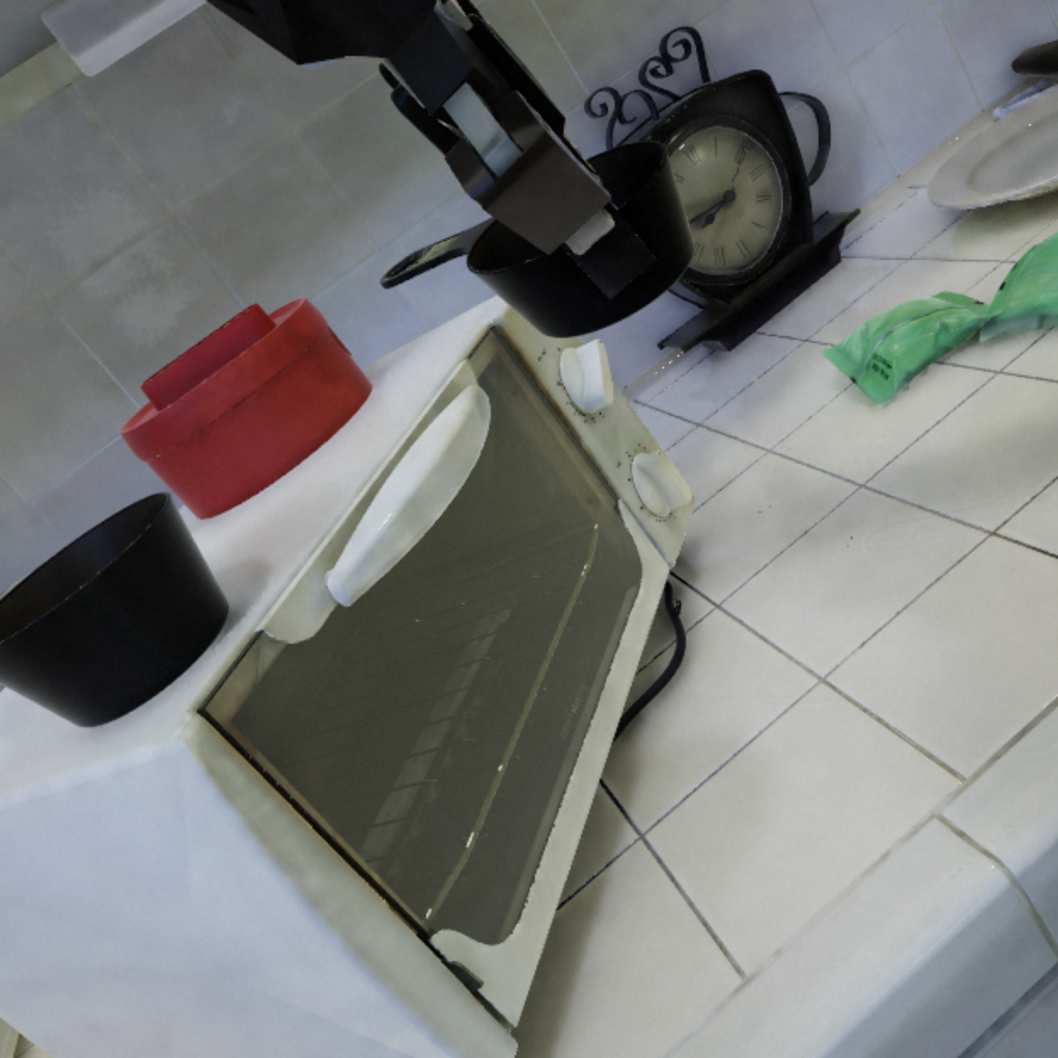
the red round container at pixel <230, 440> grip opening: 117mm
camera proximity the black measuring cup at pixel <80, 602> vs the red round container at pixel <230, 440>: the black measuring cup
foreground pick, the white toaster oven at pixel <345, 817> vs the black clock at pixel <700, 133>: the white toaster oven
